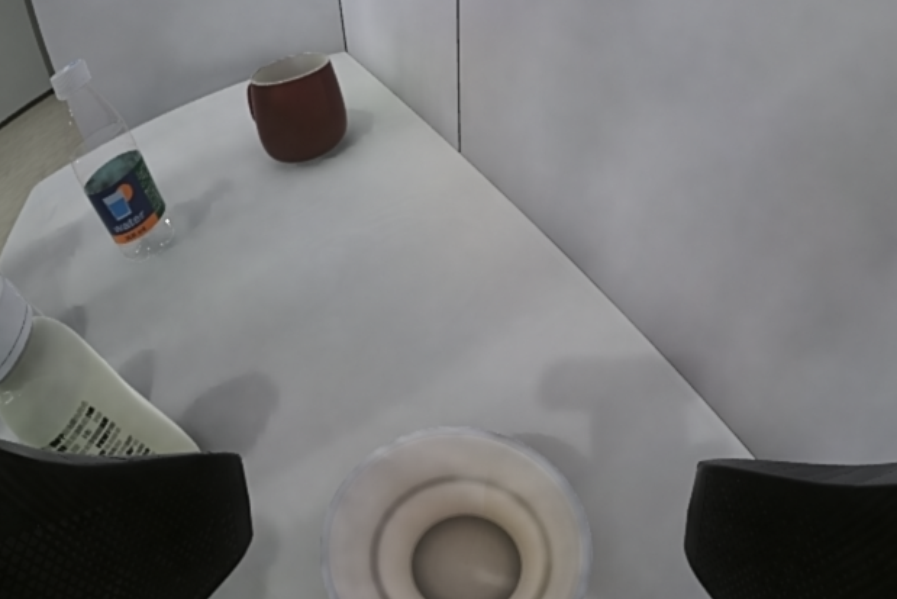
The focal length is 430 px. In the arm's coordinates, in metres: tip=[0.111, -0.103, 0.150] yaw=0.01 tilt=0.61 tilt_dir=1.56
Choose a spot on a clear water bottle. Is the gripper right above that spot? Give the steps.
Clear water bottle: at (132, 213)
Where the gripper would land: (474, 561)
Gap right in the image ≈ -0.277 m
Gap up in the image ≈ 0.195 m
Image right, in the arm's axes = (cos(yaw), sin(yaw)) = (cos(0.01), sin(0.01)) = (1.000, 0.010)
Image up, in the arm's axes = (-sin(yaw), cos(yaw)) = (-0.010, 1.000)
Move = gap right * image right + gap up * image up = -0.277 * (1.000, 0.010) + 0.195 * (-0.010, 1.000) = (-0.279, 0.192) m
Goal = tip + move = (0.111, -0.103) + (-0.279, 0.192) = (-0.168, 0.089) m
Distance to move = sqrt((-0.279)^2 + 0.192^2) = 0.339 m
Lined up (within 0.02 m)? 0.339 >= 0.02, so no
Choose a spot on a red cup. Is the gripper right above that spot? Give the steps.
Red cup: at (299, 110)
Where the gripper would land: (474, 561)
Gap right in the image ≈ -0.161 m
Gap up in the image ≈ 0.317 m
Image right, in the arm's axes = (cos(yaw), sin(yaw)) = (cos(0.01), sin(0.01)) = (1.000, 0.010)
Image up, in the arm's axes = (-sin(yaw), cos(yaw)) = (-0.010, 1.000)
Move = gap right * image right + gap up * image up = -0.161 * (1.000, 0.010) + 0.317 * (-0.010, 1.000) = (-0.164, 0.315) m
Goal = tip + move = (0.111, -0.103) + (-0.164, 0.315) = (-0.053, 0.212) m
Distance to move = sqrt((-0.164)^2 + 0.315^2) = 0.355 m
Lined up (within 0.02 m)? 0.355 >= 0.02, so no
